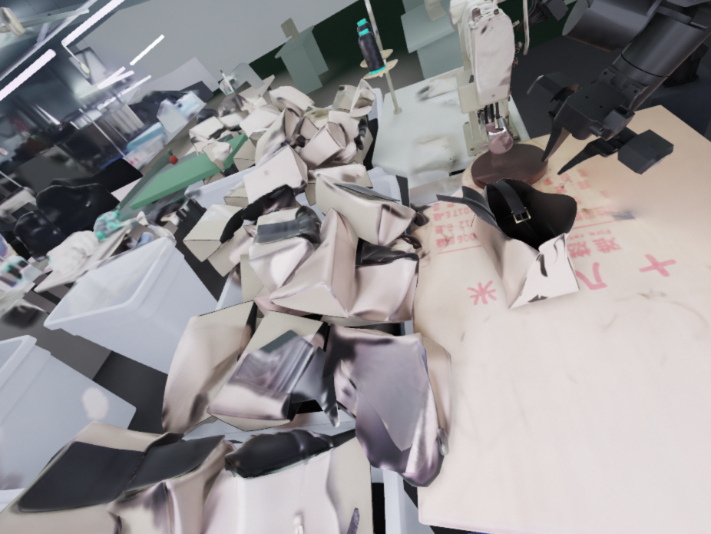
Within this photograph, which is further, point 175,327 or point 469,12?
point 175,327

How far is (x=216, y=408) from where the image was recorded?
626 mm

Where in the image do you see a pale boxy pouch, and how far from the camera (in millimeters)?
(262, 182), 1033 millimeters

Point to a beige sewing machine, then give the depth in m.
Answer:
[481, 96], 0.700 m

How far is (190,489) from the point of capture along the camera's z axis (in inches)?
19.77

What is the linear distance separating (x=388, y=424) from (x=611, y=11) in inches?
23.10

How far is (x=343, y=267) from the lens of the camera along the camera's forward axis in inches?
28.24

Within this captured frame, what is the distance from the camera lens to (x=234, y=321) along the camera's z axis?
819mm

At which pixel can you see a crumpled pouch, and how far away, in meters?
[295,370], 0.637 meters

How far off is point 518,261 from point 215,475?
65.0cm

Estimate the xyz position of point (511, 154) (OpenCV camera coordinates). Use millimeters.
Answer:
(441, -320, 901)

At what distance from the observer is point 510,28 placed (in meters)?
0.604

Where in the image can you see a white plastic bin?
[153,303]

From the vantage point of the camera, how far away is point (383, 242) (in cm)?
80.7

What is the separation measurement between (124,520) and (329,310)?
44.8 cm

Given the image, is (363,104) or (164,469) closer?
(164,469)

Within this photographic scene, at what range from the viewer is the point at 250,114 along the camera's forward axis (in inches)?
75.58

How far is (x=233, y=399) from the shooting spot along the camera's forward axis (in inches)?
24.90

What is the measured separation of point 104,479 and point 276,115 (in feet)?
5.854

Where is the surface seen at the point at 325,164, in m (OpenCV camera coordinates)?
(-0.113, -0.390, 1.184)

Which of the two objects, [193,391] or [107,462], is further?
[193,391]
